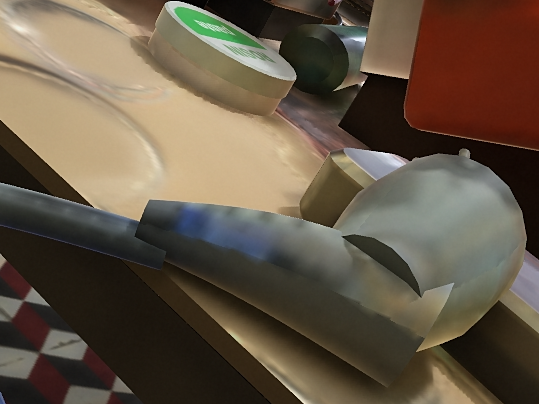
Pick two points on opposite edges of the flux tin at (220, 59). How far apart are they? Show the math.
True size ≈ 5.8 cm
Edge pixels: (155, 23), (285, 96)
Apparent size = √((285 - 155)² + (96 - 23)²) = 149 px
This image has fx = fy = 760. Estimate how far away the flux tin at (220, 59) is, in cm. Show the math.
Depth = focal length × true size / apparent size = 760 × 5.8 / 149 = 29.6 cm
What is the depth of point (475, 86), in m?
0.263
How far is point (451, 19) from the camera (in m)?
0.265
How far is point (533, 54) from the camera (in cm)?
25.3
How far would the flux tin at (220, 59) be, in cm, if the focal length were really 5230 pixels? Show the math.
Depth = focal length × true size / apparent size = 5230 × 5.8 / 149 = 203.6 cm
